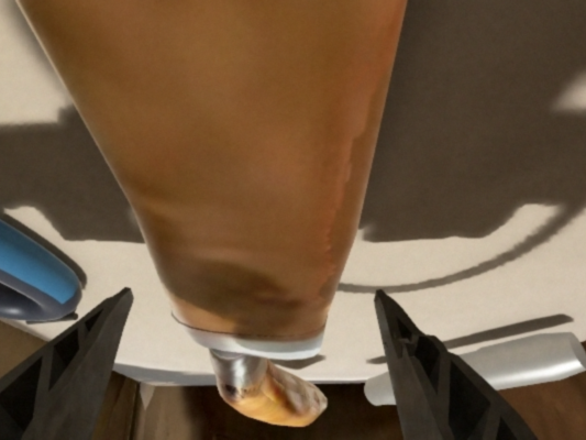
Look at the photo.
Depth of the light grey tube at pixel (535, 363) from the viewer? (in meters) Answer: About 0.182 meters
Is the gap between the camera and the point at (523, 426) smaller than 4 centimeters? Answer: No
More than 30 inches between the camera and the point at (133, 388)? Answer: No
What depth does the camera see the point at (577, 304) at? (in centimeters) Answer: About 17.4 centimeters
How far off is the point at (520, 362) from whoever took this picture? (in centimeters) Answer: About 18.6 centimeters
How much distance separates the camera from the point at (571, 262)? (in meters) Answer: About 0.138 meters
